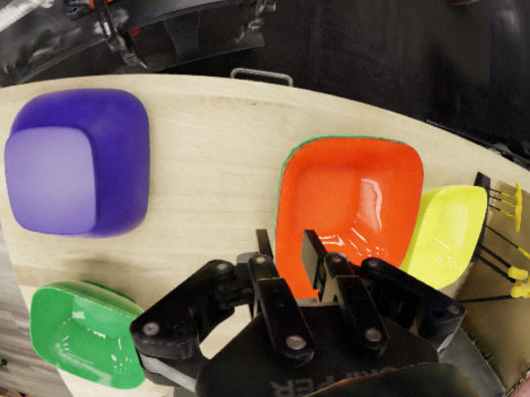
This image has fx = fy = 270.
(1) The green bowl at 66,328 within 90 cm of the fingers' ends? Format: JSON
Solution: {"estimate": true}
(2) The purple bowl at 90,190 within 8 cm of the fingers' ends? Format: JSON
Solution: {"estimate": false}
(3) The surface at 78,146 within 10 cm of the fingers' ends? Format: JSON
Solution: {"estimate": false}
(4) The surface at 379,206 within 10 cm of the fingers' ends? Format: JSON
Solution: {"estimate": false}
